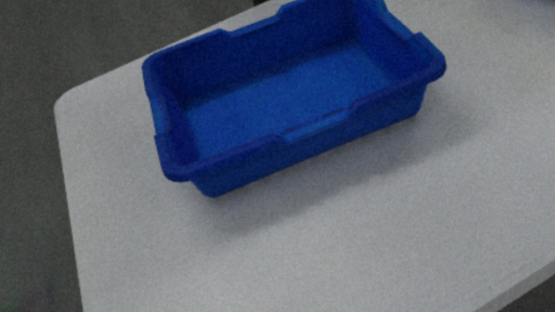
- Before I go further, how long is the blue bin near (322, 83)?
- 0.320 m
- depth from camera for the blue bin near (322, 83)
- 0.616 m
